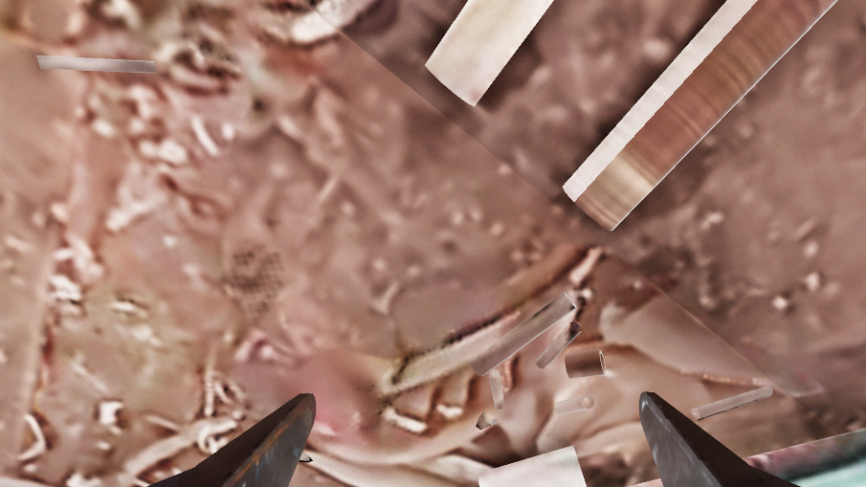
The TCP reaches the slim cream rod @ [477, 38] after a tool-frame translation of 0.1 cm left, 7.9 cm up and 4.7 cm forward.
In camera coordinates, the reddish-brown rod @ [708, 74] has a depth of 12.3 cm.
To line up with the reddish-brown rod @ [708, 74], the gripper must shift right.
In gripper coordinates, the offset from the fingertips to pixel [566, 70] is 2.7 cm right, 7.2 cm up and 6.6 cm forward.
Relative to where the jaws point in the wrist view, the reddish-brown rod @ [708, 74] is 7.0 cm up.
